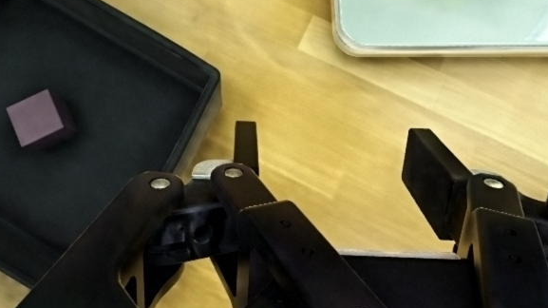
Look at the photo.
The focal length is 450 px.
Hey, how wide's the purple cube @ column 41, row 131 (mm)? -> 33 millimetres.
